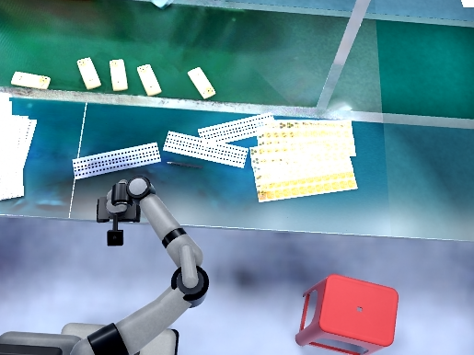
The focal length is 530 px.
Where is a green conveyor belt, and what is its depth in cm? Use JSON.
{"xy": [27, 39], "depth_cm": 204.0}
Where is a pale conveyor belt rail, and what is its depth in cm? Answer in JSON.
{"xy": [316, 113], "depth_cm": 200.8}
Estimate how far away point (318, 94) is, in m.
2.048
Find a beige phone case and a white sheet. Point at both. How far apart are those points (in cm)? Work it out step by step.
Beige phone case: pixel (121, 78), depth ≈ 199.3 cm
White sheet: pixel (80, 166), depth ≈ 184.8 cm
Offset in the image plane ≈ 34.9 cm
Depth offset = 199.3 - 184.8 = 14.5 cm
Total distance = sqrt(offset in the image plane^2 + depth offset^2) = sqrt(34.9^2 + 14.5^2) = 37.8 cm
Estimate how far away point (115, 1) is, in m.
2.143
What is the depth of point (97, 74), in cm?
200.1
